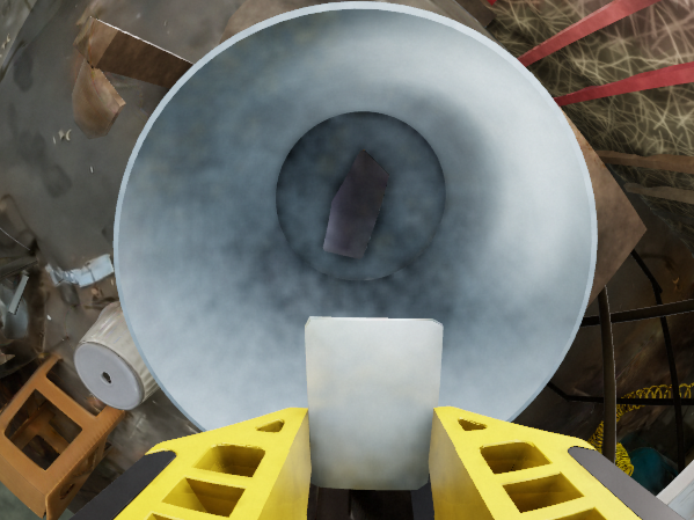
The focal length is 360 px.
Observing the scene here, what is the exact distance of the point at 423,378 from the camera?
0.07 meters

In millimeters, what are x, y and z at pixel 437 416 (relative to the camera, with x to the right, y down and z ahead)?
(20, 35, 73)

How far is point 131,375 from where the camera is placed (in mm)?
732

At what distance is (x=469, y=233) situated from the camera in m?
0.28

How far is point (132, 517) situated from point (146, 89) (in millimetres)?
893

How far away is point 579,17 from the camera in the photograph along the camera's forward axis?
14.20 inches

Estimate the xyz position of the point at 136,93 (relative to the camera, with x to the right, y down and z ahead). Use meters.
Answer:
(-0.506, -0.383, 0.687)

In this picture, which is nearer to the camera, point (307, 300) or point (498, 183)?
point (498, 183)

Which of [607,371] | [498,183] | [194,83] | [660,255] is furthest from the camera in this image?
[660,255]

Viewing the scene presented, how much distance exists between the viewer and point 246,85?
155mm

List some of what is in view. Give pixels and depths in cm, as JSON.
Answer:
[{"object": "orange plastic stool", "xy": [52, 488], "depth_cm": 61.2}, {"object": "pale blue wrapper strip", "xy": [95, 268], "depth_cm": 81.0}, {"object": "flat angular block", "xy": [369, 195], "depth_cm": 34.0}, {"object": "white rectangular slab", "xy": [384, 400], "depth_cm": 7.6}]

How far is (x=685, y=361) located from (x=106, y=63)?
1.79 metres

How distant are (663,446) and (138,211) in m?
2.00

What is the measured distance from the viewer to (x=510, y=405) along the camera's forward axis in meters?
0.15

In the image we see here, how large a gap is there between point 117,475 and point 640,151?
6.563ft

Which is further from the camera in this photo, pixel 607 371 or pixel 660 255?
pixel 660 255

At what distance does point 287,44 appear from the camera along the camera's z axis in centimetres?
13.1

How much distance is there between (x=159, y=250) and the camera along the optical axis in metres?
0.17
